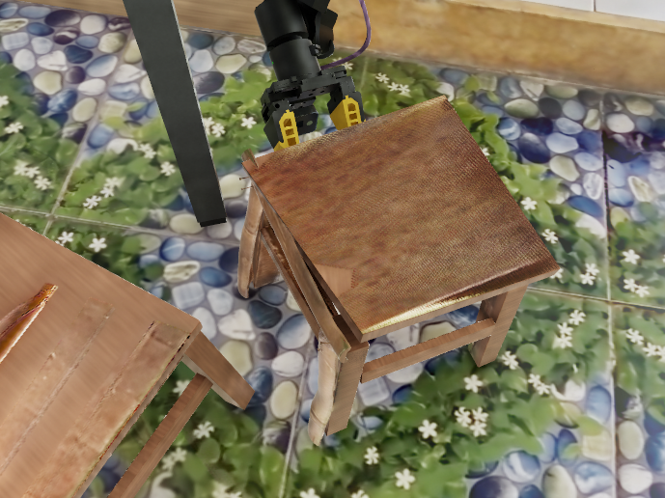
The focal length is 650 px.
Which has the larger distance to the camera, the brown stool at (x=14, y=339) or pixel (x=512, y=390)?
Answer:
pixel (x=512, y=390)
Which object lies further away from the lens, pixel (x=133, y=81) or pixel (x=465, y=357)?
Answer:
pixel (x=133, y=81)
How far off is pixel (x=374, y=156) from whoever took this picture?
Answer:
68.9 cm
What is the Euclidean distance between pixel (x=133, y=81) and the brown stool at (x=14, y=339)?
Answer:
60.5 cm
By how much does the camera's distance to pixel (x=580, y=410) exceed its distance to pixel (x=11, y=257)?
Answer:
17.8 cm
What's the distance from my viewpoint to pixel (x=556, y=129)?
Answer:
105.1 cm
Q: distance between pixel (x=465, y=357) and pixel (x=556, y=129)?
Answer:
43.6 cm
